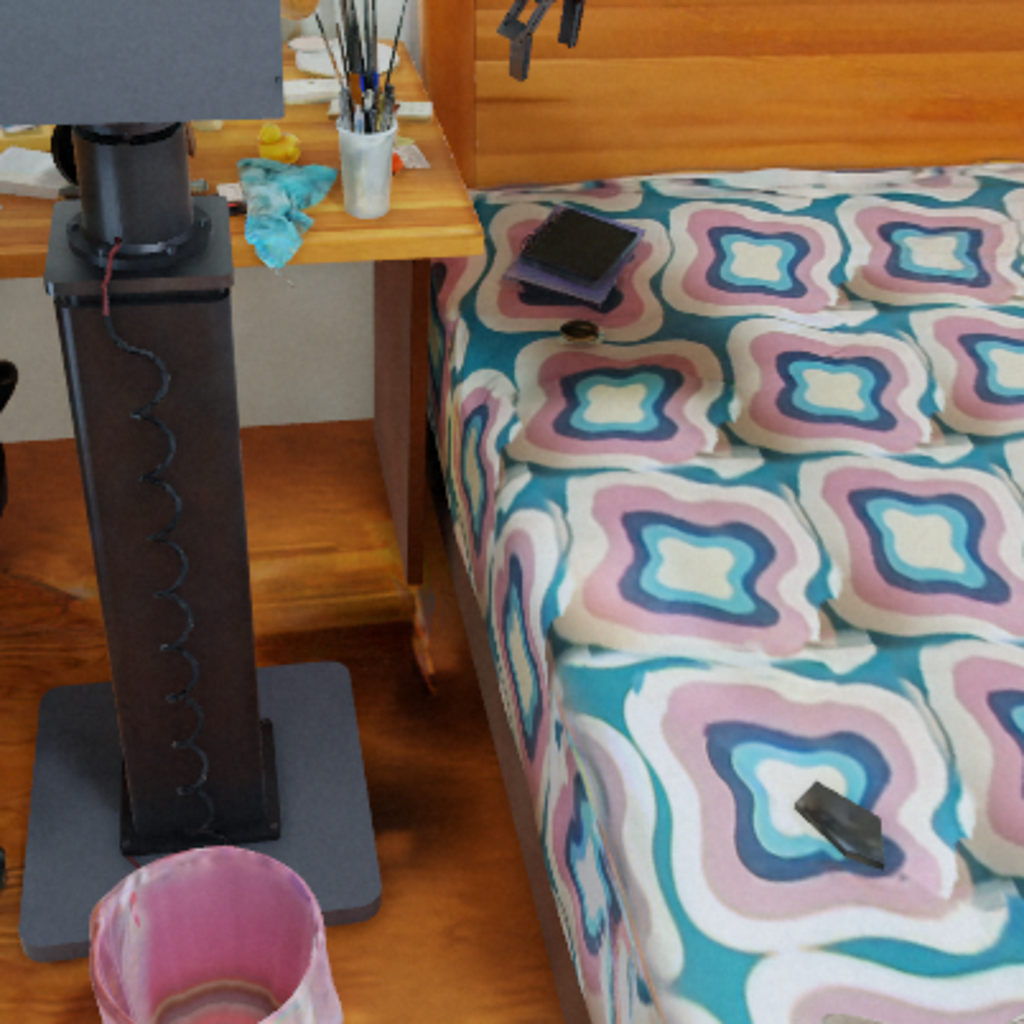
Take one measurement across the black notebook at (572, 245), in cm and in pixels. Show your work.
Actual size ≈ 13.0 cm
Edge pixels: (535, 231), (618, 263)
Apparent size = sqrt((618 - 535)^2 + (263 - 231)^2) = 89 px
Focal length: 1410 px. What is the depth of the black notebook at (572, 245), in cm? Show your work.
Depth = focal length * actual size / apparent size = 1410 * 13.0 / 89 = 206.0 cm
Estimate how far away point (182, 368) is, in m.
1.35
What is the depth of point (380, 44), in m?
2.08
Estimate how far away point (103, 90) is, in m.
1.18
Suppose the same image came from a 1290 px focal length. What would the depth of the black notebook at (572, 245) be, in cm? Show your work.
Depth = focal length * actual size / apparent size = 1290 * 13.0 / 89 = 188.4 cm
